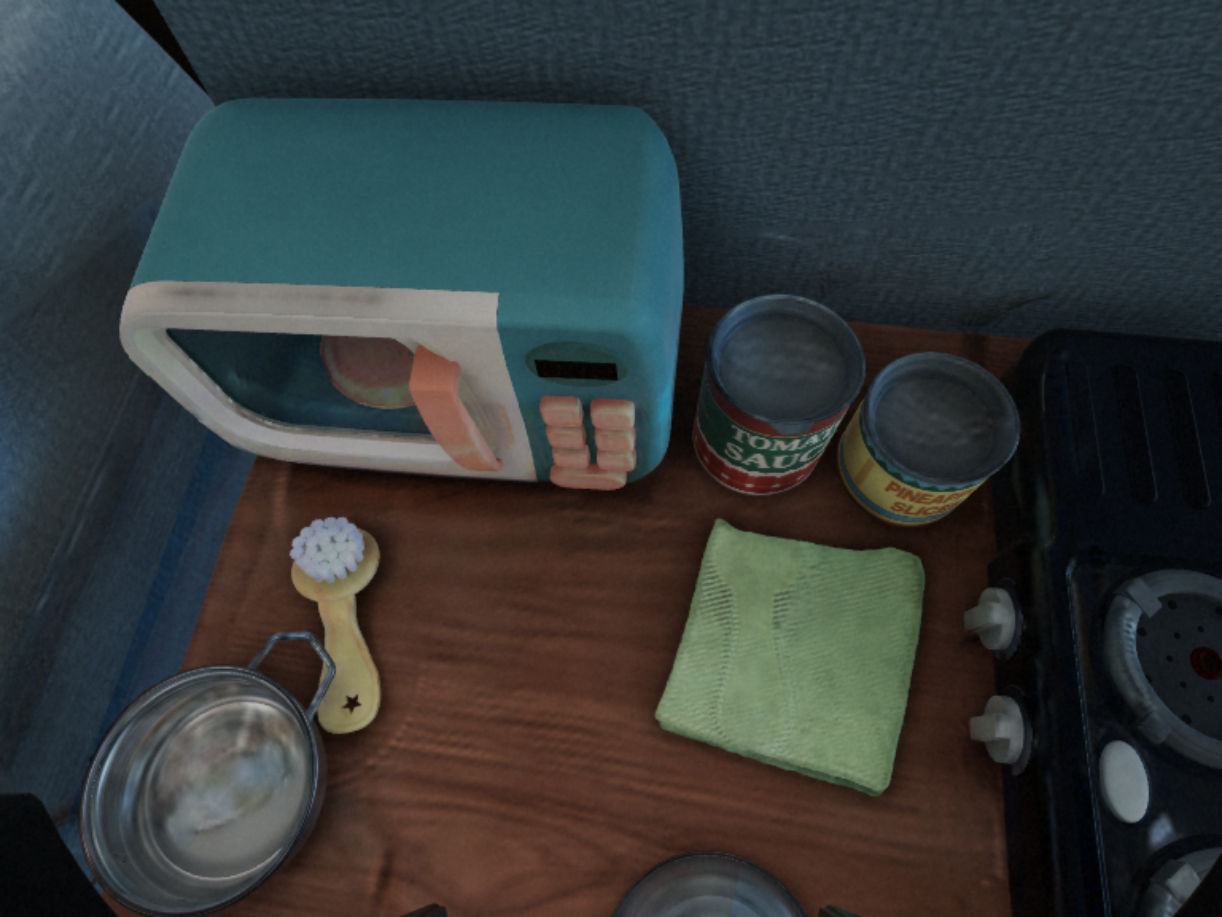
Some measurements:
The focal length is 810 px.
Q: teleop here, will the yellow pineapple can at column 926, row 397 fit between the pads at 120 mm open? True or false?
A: True
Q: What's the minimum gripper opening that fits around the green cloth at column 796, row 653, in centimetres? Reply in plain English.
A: Edge to edge, the green cloth at column 796, row 653 spans 10.4 cm.
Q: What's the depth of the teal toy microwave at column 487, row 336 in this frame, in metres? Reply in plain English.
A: The teal toy microwave at column 487, row 336 has a depth from the camera of 0.287 m.
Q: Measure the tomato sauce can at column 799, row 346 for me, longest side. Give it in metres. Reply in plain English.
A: The longest side of the tomato sauce can at column 799, row 346 is approximately 0.100 m.
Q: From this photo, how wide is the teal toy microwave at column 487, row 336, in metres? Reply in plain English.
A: Edge to edge, the teal toy microwave at column 487, row 336 spans about 0.201 m.
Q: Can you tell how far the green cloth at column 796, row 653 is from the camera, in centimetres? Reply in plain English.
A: The green cloth at column 796, row 653 appears at a camera distance of 37.4 cm.
